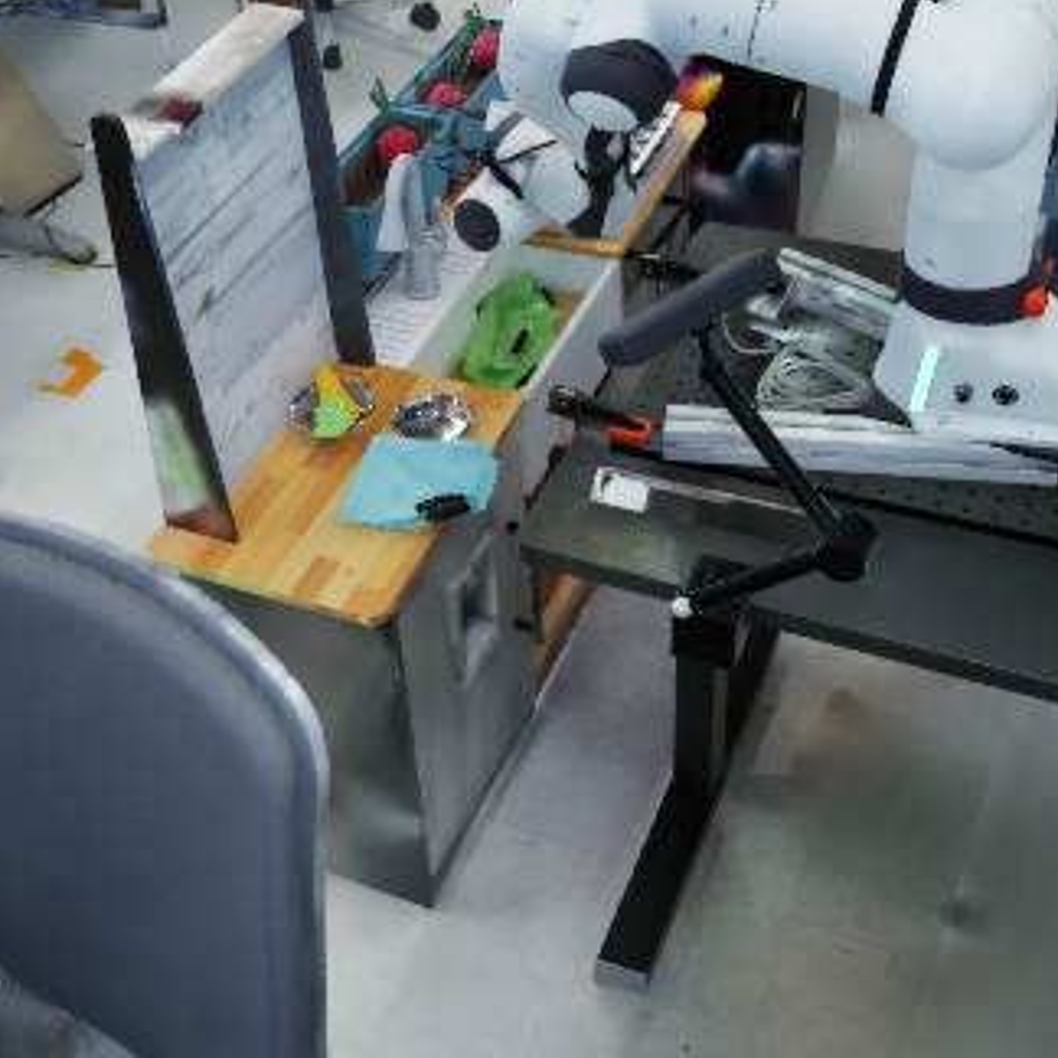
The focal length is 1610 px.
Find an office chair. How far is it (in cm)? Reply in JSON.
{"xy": [132, 925], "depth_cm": 118.4}
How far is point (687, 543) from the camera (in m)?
1.491
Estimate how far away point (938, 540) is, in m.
1.466
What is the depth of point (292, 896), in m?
0.983
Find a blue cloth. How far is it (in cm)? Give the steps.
Position in the image: (400, 494)
Edge pixels: (353, 481), (492, 490)
Size in pixels = sqrt((492 - 353)^2 + (490 - 481)^2) = 139 px
Actual size ≈ 15.6 cm
Distance from the camera = focal length * actual size / size in pixels = 1610 * 15.6 / 139 = 180.7 cm
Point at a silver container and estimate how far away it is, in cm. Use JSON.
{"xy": [298, 406], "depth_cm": 189.3}
